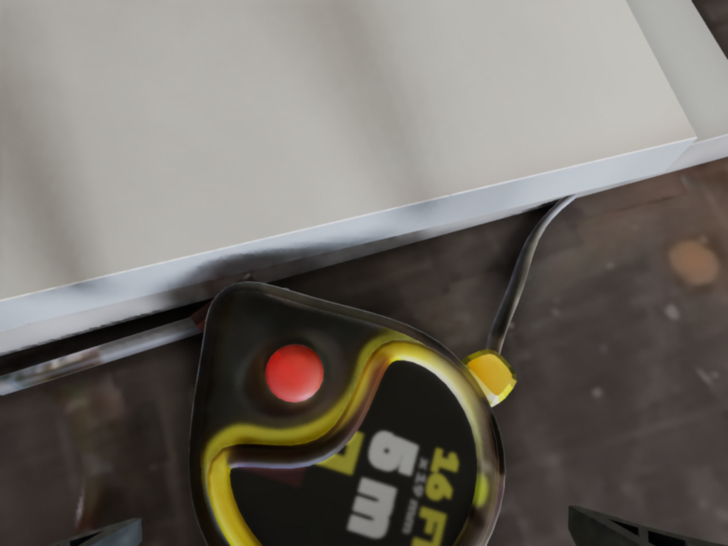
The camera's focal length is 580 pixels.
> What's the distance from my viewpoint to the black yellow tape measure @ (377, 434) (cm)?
12.5 cm
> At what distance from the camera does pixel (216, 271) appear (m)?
0.149 m
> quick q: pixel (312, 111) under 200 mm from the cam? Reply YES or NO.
YES
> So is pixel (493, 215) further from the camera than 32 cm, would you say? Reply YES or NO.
NO
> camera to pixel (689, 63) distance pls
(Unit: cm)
17.9 cm
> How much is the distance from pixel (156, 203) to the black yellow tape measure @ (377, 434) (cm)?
7.6 cm
